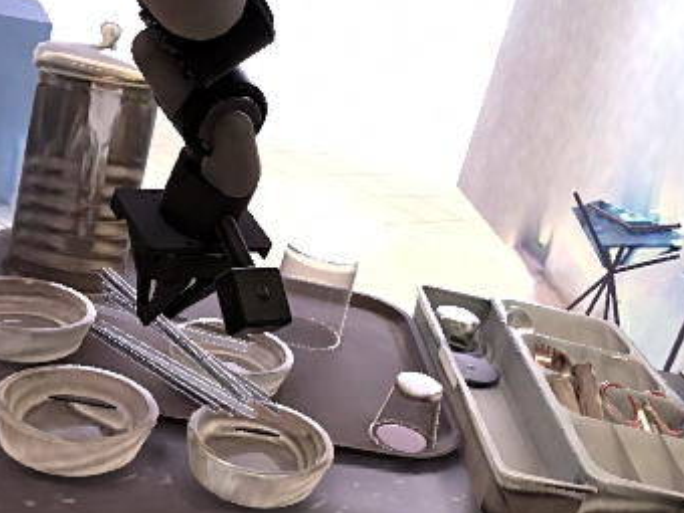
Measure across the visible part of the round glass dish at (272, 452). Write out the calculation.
Physical size ≈ 10.1 cm
Edge pixels: (189, 461), (333, 447)
Apparent size = sqrt((333 - 189)^2 + (461 - 447)^2) = 145 px
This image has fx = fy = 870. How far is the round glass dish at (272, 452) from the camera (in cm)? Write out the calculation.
Depth = focal length * physical size / apparent size = 870 * 10.1 / 145 = 60.6 cm
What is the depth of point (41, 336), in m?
0.66
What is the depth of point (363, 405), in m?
0.78
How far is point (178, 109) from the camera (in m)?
0.53
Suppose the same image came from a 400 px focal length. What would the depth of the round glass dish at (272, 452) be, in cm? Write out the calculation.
Depth = focal length * physical size / apparent size = 400 * 10.1 / 145 = 27.9 cm
